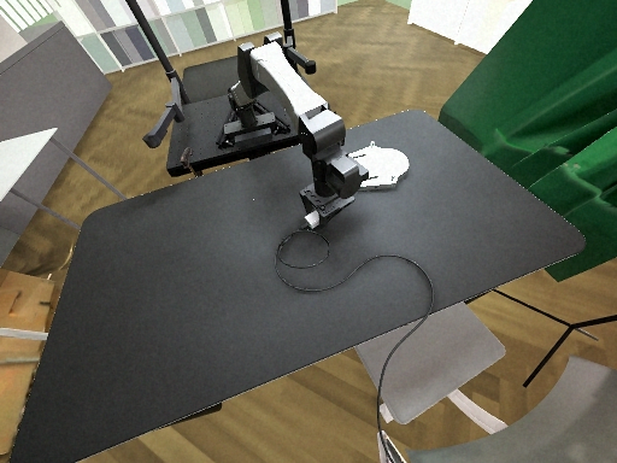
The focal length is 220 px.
sensor-to-surface at (304, 177) distance - 29.0 inches
the surface at (171, 197) z-depth - 29.9 inches
the surface at (456, 322) distance from viewpoint - 28.6 inches
